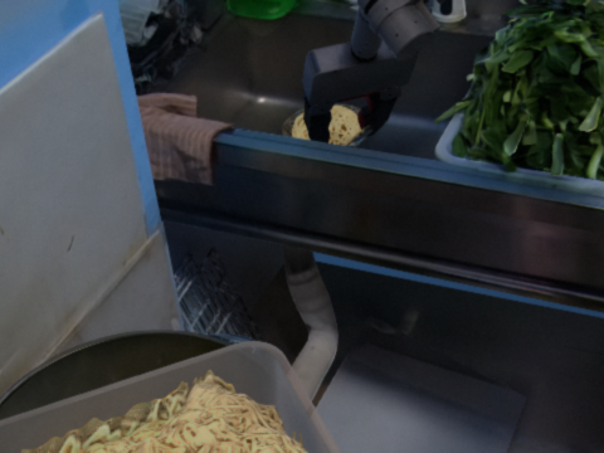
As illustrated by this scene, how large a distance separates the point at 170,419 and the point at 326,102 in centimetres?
77.4

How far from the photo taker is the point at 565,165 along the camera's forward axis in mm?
1753

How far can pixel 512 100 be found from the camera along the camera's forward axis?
5.917 feet

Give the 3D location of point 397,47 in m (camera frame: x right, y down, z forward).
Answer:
(0.135, -0.255, 1.636)

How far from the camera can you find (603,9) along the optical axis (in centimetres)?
180.8

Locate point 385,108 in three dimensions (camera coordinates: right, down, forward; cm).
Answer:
(14.6, -20.6, 201.1)

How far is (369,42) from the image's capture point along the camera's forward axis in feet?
5.757

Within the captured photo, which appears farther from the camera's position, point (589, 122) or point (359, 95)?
point (359, 95)

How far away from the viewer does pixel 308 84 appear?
1.866 meters

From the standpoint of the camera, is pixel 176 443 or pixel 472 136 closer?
pixel 176 443

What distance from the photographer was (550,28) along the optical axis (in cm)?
177.8

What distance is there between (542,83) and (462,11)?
452mm

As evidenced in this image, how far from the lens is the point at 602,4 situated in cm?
187.3

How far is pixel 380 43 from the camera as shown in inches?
69.97

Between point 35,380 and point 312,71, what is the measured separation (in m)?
0.660

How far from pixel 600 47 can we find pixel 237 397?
86.3 cm

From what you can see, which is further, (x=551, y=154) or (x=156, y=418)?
(x=551, y=154)
